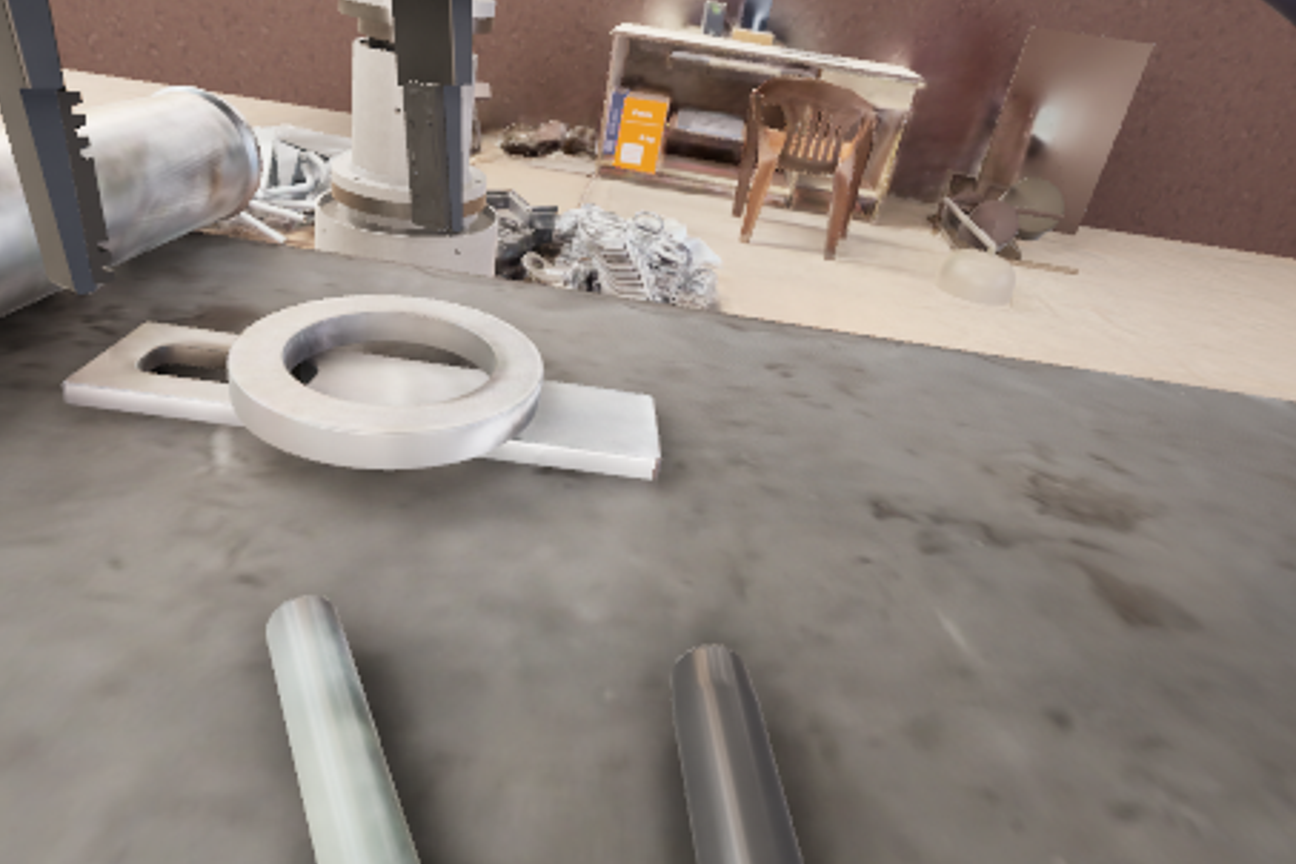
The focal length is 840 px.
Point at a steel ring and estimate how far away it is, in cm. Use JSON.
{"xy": [330, 321], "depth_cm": 25.9}
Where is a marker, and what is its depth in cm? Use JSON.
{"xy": [344, 742], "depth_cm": 13.2}
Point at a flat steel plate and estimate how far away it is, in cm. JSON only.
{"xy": [127, 359], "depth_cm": 24.1}
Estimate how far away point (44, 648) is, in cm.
15.6
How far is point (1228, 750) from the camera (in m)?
0.174
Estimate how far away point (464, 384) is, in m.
0.255
